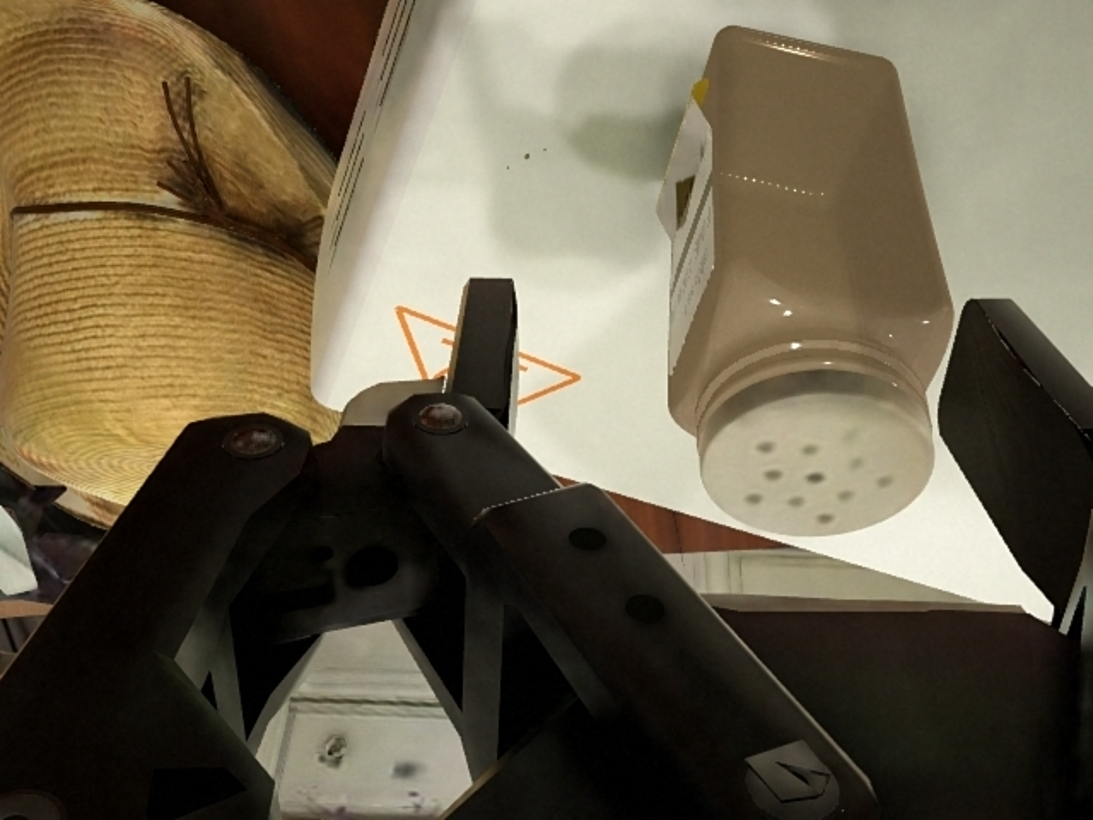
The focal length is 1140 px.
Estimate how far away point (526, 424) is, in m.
0.35
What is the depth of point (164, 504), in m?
0.10
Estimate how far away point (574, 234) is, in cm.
29.2
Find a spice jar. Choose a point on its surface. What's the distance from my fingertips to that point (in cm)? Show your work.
Where the fingertips would meet: pixel (726, 330), depth ≈ 17.1 cm
Spice jar: pixel (812, 263), depth ≈ 19.5 cm
Forward = object depth - fingertip depth = 19.5 - 17.1 = 2.4 cm
Right of the fingertips ≈ 1.8 cm
Down from the fingertips ≈ -1.3 cm
Total distance = sqrt(forward^2 + right^2 + down^2) = sqrt(2.4^2 + 1.8^2 + (-1.3)^2) = 3.3 cm
